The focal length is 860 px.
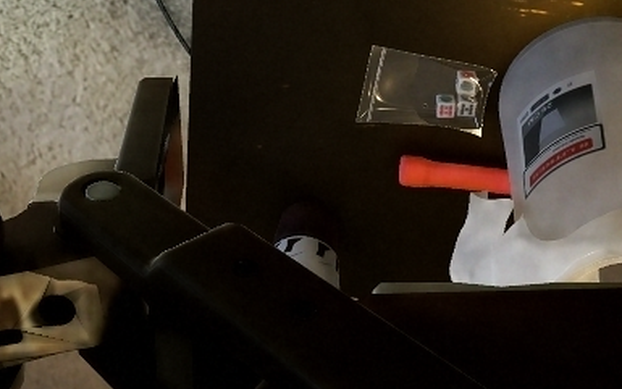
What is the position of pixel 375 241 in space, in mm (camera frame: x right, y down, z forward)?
(68, 49, 918)

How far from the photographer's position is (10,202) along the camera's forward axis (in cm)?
143.7

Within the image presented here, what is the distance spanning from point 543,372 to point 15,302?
0.06m

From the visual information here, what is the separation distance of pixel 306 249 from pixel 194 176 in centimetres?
14.6

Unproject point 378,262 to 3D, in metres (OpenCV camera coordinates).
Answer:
(0.072, 0.072, 0.936)

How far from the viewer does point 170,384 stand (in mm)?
102

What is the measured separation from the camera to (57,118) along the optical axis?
52.16 inches

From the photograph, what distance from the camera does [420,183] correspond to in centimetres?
82.4

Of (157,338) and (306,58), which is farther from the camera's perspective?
(306,58)

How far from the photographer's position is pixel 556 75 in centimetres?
68.4

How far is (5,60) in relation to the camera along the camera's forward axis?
1.26 meters

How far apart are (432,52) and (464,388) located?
0.71 meters

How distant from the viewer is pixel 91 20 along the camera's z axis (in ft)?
3.98

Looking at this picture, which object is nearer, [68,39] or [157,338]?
[157,338]

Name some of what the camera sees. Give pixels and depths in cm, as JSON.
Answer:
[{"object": "badminton racket", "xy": [449, 173], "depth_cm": 82.1}, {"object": "clear plastic zip bag", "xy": [449, 96], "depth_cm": 77.9}]

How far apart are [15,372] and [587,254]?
1.307 ft

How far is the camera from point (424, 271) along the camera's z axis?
0.94 m
